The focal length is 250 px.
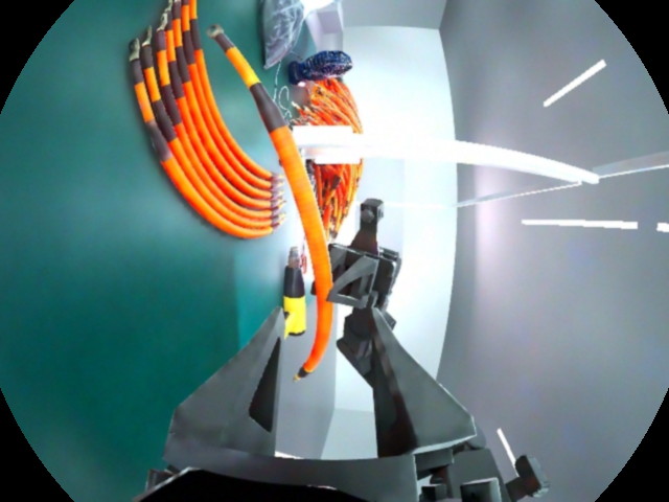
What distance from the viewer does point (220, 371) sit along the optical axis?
73mm

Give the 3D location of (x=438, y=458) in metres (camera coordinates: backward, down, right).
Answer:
(-0.058, 0.070, 0.035)

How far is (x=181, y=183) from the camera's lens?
28.0 cm

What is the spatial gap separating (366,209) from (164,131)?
0.928 feet

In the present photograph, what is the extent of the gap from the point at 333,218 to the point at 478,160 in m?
0.732

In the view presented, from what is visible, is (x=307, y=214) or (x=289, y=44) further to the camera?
(x=289, y=44)

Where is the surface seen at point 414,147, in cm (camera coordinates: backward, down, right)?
(-65.6, -29.9, 23.2)

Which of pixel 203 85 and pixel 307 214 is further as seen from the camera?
pixel 203 85

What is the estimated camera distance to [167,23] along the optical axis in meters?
0.172

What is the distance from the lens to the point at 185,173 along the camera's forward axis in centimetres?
28.8

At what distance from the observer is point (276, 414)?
4.00 inches

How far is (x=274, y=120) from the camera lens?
19.0cm

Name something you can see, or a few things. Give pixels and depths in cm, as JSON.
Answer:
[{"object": "white beams", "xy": [395, 145], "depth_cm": 65.6}, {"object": "orange cable", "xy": [285, 157], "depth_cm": 20.1}, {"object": "small dark blue fan", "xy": [335, 62], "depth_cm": 59.2}]

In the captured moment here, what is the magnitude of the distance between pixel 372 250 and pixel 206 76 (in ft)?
1.201

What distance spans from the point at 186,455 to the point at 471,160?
3.099 feet

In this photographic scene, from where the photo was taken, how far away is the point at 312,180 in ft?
3.104

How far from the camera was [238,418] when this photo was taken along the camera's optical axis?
61 millimetres

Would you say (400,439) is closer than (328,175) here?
Yes
